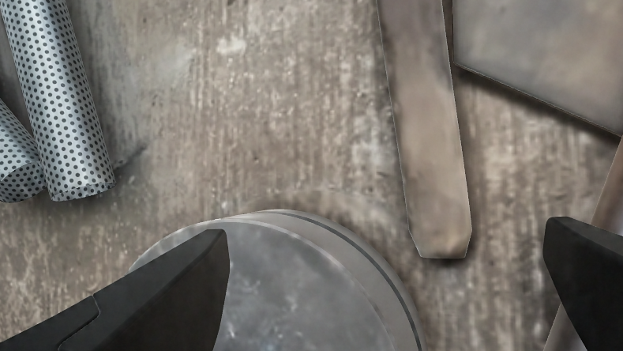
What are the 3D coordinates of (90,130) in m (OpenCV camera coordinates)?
(-0.146, -0.030, 0.343)

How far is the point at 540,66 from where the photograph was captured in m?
0.254

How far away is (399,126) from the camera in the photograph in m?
0.267

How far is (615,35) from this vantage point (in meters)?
0.241

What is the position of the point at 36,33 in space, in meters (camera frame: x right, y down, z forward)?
(-0.180, -0.094, 0.339)

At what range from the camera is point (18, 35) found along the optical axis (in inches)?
13.39

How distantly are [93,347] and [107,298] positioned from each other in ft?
0.048

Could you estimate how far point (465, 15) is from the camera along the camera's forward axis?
26.7 cm

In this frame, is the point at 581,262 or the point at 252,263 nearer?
the point at 581,262

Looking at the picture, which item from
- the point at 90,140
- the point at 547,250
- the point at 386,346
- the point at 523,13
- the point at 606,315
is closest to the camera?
the point at 606,315

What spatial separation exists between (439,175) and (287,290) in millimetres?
99

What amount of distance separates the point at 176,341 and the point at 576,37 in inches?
9.78

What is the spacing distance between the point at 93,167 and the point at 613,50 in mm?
315

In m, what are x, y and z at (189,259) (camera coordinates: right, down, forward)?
(-0.021, 0.015, 0.091)

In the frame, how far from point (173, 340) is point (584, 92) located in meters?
0.241

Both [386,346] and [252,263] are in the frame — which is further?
[252,263]

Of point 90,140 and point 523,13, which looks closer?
point 523,13

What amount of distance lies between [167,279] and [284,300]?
17.7 centimetres

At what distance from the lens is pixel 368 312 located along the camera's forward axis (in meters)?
0.237

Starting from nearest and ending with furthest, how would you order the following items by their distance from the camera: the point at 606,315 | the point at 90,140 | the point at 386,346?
the point at 606,315 < the point at 386,346 < the point at 90,140

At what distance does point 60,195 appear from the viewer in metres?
0.355

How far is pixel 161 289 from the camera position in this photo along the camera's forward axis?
79mm

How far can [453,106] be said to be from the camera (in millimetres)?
260
